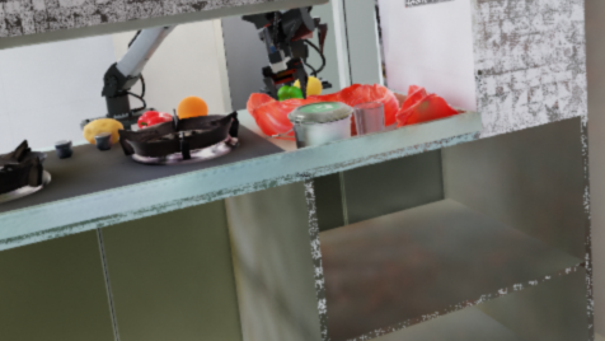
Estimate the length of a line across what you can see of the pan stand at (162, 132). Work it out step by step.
Actual span ~ 26.0 cm
Edges: (118, 131), (237, 136)
Apparent span = sqrt((237 - 118)**2 + (136 - 131)**2) = 119 px
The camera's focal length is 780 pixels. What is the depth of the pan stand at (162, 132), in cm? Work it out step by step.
Distance from the camera = focal length * actual span / apparent span = 780 * 26.0 / 119 = 170.4 cm
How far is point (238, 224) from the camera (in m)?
2.047
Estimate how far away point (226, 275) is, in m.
2.171
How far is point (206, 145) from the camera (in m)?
1.652
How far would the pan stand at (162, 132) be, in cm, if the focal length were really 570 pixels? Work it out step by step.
Distance from the camera = focal length * actual span / apparent span = 570 * 26.0 / 119 = 124.5 cm
